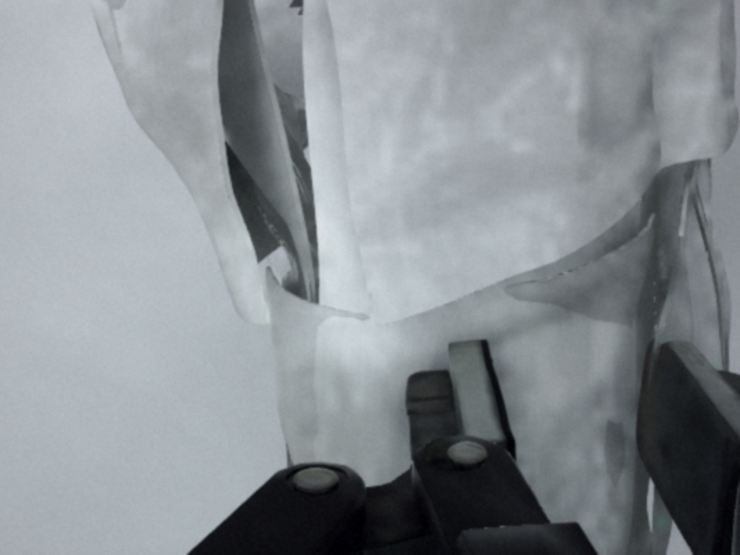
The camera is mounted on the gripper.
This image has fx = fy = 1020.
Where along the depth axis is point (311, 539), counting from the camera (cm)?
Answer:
10.7
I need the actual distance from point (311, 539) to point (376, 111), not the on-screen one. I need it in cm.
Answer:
5.3
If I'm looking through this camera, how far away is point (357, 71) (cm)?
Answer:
12.7
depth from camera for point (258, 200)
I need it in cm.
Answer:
18.2
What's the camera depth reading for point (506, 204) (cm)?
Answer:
13.9
